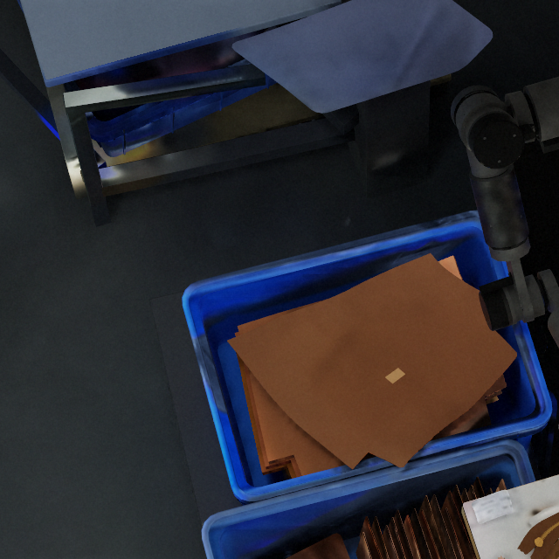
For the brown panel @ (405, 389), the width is 0.36 metres.
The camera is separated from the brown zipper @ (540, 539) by 4.18 metres.
